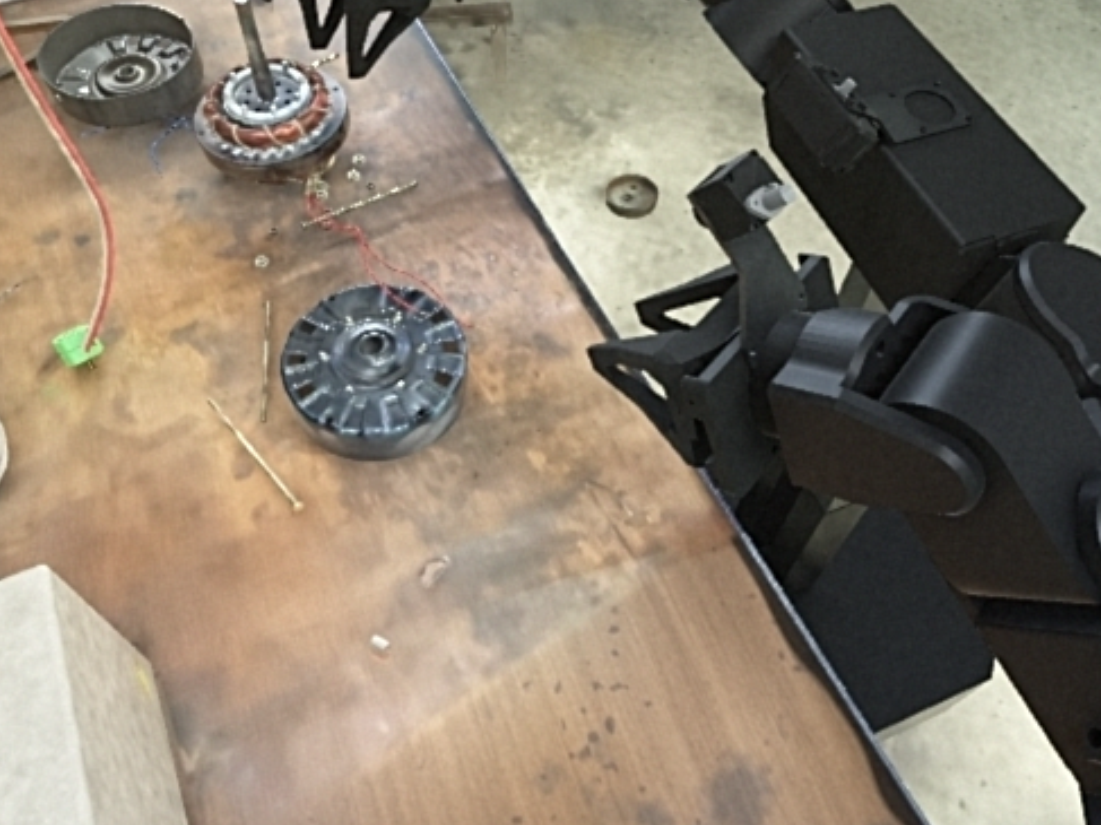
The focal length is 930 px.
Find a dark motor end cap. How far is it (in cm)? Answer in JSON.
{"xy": [360, 394], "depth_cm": 68.9}
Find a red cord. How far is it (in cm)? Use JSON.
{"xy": [41, 109], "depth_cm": 56.3}
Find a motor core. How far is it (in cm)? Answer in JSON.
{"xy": [272, 105], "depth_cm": 83.2}
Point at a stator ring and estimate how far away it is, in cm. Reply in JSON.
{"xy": [306, 143], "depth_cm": 82.7}
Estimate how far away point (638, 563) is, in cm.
67.3
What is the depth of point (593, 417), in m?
0.74
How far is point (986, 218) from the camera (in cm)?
66.3
